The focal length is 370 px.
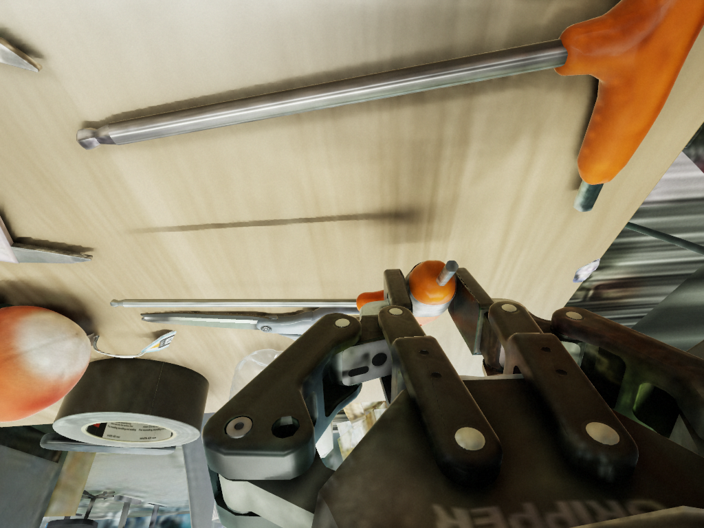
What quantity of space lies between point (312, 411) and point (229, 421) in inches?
1.15

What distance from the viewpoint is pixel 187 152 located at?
0.588 feet

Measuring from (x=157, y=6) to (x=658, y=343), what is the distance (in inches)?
7.61

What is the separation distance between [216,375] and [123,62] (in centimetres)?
31.6

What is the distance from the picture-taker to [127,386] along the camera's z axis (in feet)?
1.089

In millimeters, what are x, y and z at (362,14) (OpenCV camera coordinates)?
(4, -92, 137)

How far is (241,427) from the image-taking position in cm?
7.9

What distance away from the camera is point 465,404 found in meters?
0.079

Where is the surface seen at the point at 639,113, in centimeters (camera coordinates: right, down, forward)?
(11.7, -6.1, 15.2)

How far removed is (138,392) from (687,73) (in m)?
0.424

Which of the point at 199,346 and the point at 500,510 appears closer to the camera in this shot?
the point at 500,510

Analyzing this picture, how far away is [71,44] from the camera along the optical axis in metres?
0.140

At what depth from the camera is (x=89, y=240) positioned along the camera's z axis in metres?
0.223

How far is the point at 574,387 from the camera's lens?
0.272ft

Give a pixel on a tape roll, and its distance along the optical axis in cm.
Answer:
(157, 394), 33.9 cm

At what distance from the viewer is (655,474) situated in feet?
0.229

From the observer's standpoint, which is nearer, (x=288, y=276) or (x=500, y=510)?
(x=500, y=510)
